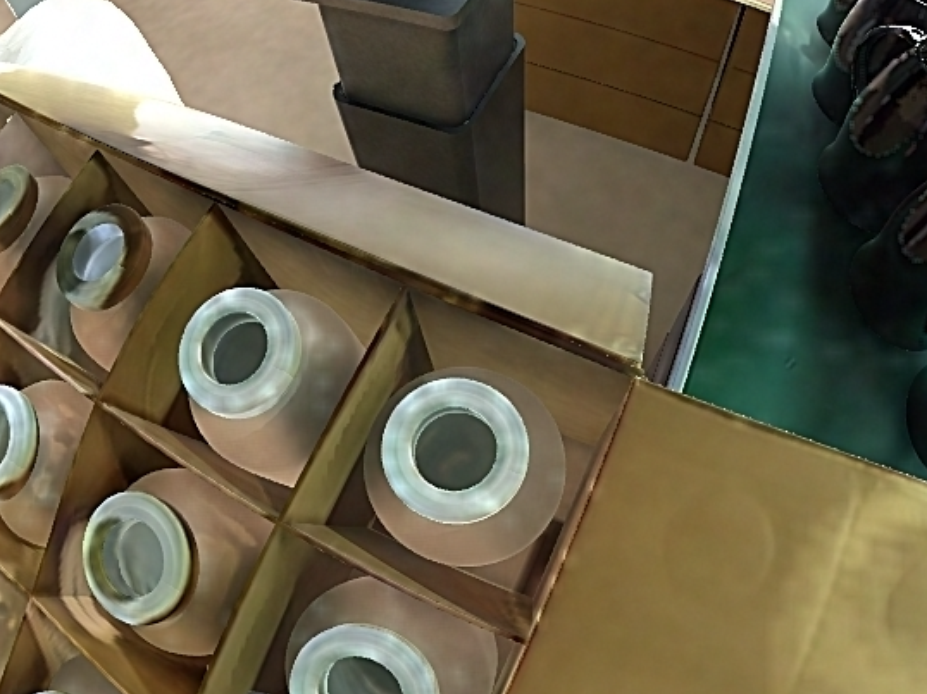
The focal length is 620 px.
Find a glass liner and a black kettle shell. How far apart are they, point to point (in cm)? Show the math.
Glass liner: pixel (481, 429), depth: about 36.7 cm
Black kettle shell: pixel (903, 272), depth: about 47.4 cm
Gap in the image plane: about 35.9 cm
Depth gap = 47.4 - 36.7 = 10.7 cm
Distance = sqrt(gap in the image plane^2 + depth gap^2) = sqrt(35.9^2 + 10.7^2) = 37.5 cm
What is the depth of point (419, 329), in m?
0.302
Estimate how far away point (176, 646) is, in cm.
21.1
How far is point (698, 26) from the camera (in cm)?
119.0
